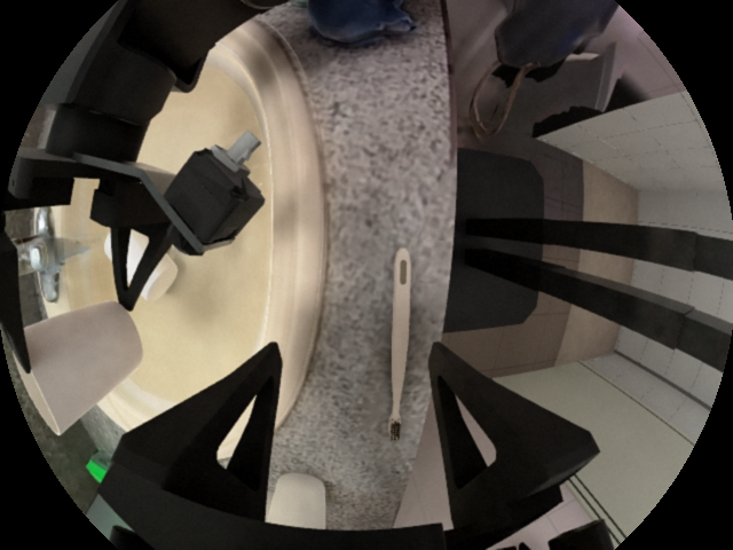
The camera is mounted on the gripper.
Question: What's the range from the camera to the white toothbrush seen at (400, 330)? No need to be exact.
Answer: 7 inches

Question: What is the depth value of the cream sink seen at (293, 180)? No need to be exact.
Answer: 7 inches

Question: Tell me how far into the scene the white cup seen at (93, 356) sits, measured from the camera. No need to be exact.
Answer: 3 inches

